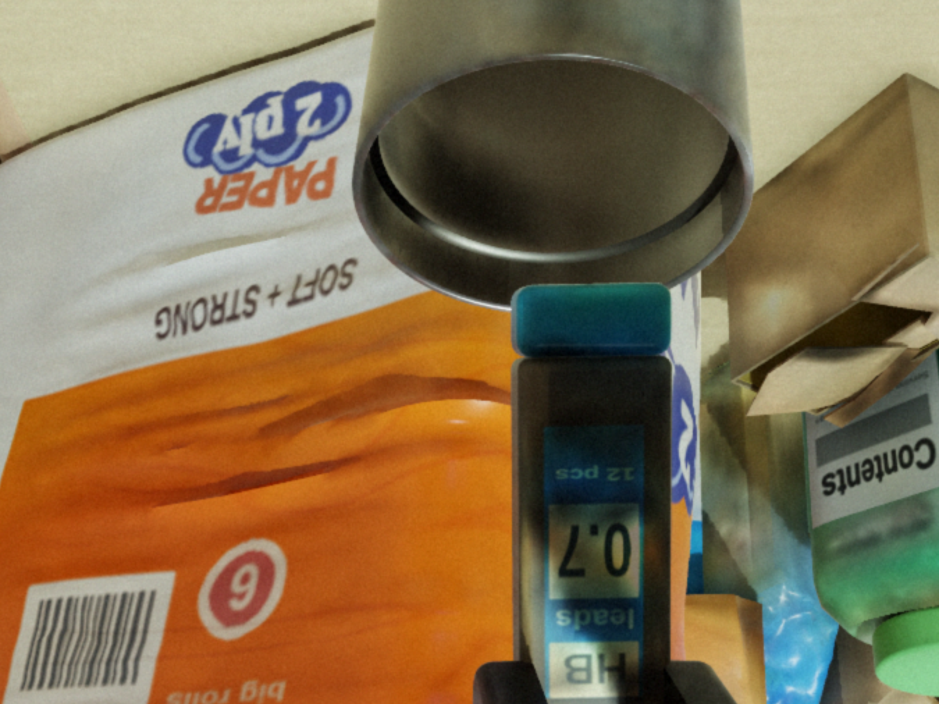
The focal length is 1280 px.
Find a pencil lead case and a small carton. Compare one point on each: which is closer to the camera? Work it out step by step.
Pencil lead case: at (566, 590), depth ≈ 16.1 cm
Small carton: at (840, 245), depth ≈ 49.6 cm
Comparison: 16.1 < 49.6
Closer to the camera: pencil lead case
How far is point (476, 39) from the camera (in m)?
0.231
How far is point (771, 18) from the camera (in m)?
0.475
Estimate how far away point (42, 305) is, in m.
0.523
